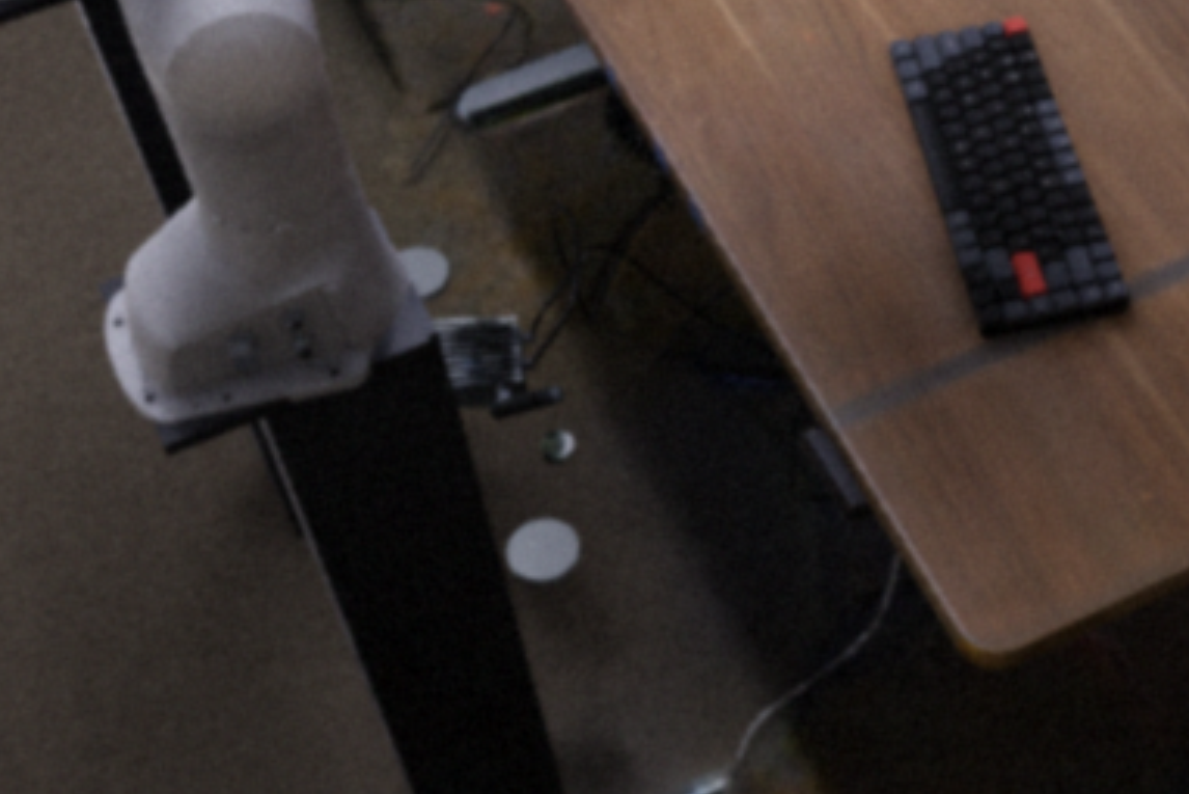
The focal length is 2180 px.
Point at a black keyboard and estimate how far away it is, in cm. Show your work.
Pixel: (982, 88)
Endpoints: (937, 201), (1076, 155)
Apparent size = sqrt((1076 - 937)^2 + (201 - 155)^2) = 146 px
Actual size: about 11.6 cm
Depth = focal length * actual size / apparent size = 2180 * 11.6 / 146 = 173.2 cm
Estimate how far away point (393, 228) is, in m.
2.842
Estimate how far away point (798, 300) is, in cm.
163.8
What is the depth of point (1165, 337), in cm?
161.0
